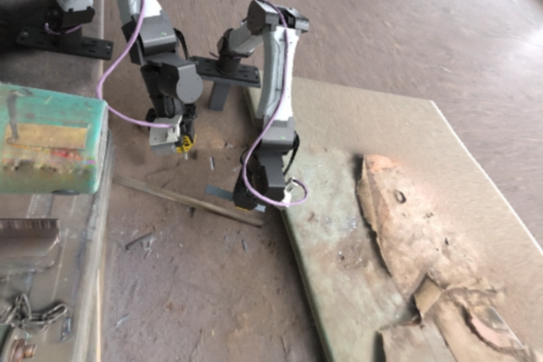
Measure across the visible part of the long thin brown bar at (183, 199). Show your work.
Physical span: about 37.7 cm
Edges: (115, 178), (262, 224)
Span in pixels = sqrt((262 - 115)^2 + (224 - 178)^2) = 154 px
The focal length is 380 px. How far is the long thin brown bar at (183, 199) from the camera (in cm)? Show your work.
Depth = focal length * physical span / span in pixels = 380 * 37.7 / 154 = 93.0 cm
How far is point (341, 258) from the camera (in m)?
0.95
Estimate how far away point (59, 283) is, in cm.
55.3
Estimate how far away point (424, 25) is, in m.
2.38
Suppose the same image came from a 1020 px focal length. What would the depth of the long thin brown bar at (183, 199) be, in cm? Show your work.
Depth = focal length * physical span / span in pixels = 1020 * 37.7 / 154 = 249.7 cm
